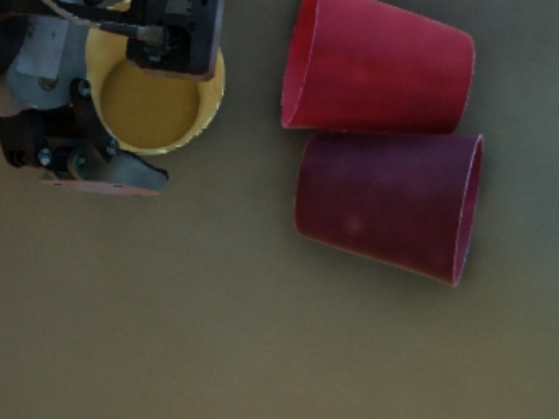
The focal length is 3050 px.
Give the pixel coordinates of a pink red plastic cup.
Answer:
(394, 89)

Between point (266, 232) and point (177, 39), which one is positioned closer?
point (177, 39)

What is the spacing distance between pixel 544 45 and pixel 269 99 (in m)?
0.15

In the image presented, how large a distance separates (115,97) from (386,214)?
0.538 feet

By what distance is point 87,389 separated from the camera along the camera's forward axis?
1.56 metres

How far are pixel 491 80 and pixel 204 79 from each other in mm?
296

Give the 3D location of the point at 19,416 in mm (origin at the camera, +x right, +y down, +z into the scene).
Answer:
(-133, 106, 1563)

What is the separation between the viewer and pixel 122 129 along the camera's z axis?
1.58 metres

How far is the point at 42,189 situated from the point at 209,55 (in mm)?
285

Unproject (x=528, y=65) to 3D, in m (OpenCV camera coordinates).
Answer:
(0.129, -0.075, 1.587)

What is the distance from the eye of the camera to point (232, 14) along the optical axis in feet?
5.21

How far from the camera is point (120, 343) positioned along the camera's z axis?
1.57 metres

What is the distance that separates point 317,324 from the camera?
157.1 cm

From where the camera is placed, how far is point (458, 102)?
1532mm

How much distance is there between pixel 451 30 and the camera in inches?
60.75

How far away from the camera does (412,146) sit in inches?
59.96

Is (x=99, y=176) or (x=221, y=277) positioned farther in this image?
(x=221, y=277)

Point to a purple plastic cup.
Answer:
[384, 196]
